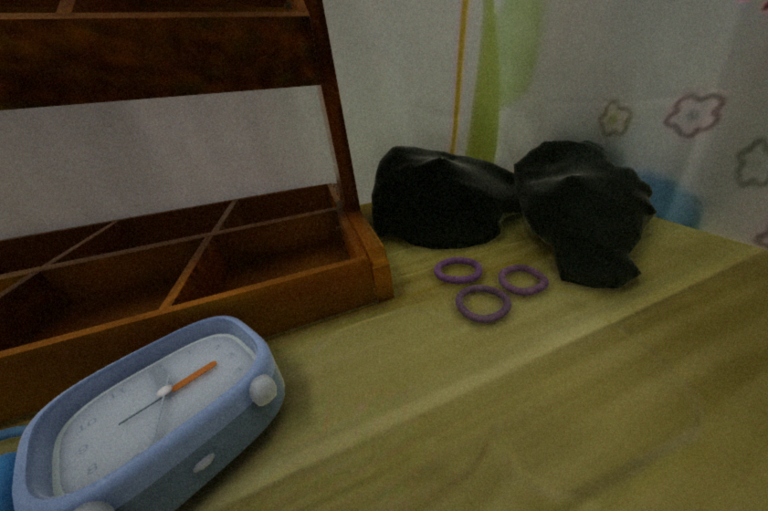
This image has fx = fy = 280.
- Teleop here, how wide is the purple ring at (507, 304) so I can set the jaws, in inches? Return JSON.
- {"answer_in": 1.6}
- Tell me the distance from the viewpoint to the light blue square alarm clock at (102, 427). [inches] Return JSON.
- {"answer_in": 4.7}
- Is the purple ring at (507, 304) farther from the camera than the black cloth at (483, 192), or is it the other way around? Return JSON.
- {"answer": "black cloth"}
